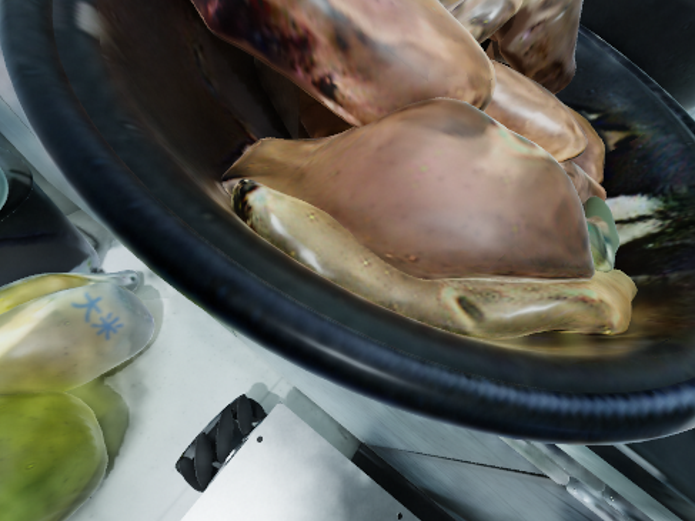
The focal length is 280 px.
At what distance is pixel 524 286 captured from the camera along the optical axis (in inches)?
3.26

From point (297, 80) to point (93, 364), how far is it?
80.1cm

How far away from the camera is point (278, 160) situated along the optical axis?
0.12 metres

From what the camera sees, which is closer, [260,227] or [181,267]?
[181,267]

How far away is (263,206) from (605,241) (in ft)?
0.47

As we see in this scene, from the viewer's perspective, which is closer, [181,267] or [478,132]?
[181,267]

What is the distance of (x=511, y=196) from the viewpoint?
70mm

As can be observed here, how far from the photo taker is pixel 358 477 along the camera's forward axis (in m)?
0.47

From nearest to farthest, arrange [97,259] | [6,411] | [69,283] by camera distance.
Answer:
[6,411]
[69,283]
[97,259]

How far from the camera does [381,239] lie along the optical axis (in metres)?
0.08

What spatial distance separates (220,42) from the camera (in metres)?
0.15

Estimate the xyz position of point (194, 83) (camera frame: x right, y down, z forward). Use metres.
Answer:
(-0.063, -0.075, 0.132)

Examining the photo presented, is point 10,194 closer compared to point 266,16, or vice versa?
point 266,16

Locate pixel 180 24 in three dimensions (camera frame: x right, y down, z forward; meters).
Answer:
(-0.066, -0.096, 0.129)

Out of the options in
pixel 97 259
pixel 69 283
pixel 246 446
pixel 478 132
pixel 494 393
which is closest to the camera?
pixel 494 393

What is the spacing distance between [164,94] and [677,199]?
234 mm

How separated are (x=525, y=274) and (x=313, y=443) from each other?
52.8 cm

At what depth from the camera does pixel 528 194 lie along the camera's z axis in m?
0.07

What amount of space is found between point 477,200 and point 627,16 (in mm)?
231

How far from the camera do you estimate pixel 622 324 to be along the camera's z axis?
0.08 m

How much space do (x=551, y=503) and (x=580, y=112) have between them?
0.30m

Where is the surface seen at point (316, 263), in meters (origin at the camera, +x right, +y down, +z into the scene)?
(-0.008, 0.001, 0.080)

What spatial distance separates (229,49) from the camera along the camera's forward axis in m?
0.16
